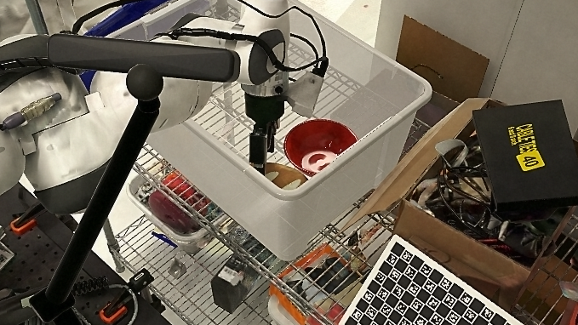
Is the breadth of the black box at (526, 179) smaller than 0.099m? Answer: no
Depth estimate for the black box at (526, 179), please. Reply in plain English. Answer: The camera is 1.040m from the black box at (526, 179).
